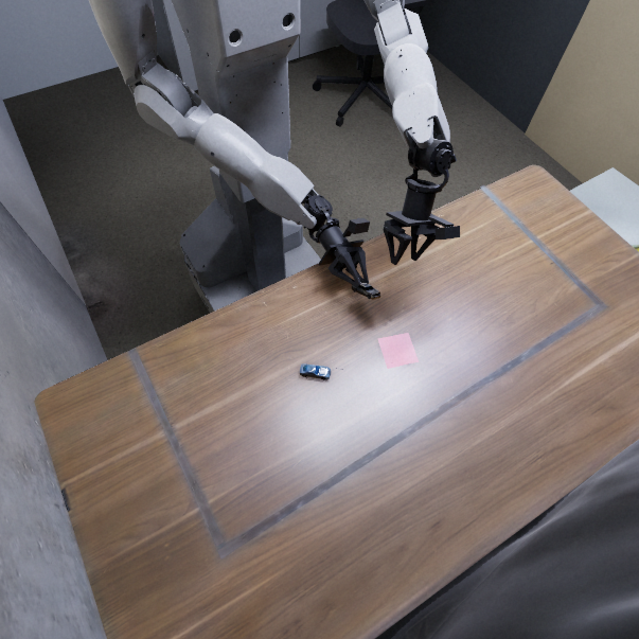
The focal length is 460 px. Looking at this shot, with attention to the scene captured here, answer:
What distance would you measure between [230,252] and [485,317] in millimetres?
1045

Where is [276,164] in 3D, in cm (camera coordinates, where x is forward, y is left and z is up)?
(106.1, 10.1, 35.8)

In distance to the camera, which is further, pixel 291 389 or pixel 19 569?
pixel 291 389

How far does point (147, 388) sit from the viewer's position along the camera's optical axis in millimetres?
992

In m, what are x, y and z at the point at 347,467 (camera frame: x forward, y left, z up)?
(0.919, -0.056, -0.300)

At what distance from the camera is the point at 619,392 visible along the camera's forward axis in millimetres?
1016

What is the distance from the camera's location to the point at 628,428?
0.975 metres

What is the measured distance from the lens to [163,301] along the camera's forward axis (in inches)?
83.54

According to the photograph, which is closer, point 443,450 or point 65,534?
point 65,534

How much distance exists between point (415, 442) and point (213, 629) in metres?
0.503

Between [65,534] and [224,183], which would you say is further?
[224,183]

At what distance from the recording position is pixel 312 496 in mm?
890

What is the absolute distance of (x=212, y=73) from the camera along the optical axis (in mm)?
1019

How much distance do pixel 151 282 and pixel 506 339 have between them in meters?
1.672

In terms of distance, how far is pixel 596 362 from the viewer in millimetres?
1051

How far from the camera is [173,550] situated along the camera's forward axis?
83.6 centimetres

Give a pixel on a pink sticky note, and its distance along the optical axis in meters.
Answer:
[398, 350], 1.053 meters

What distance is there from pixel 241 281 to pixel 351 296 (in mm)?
868
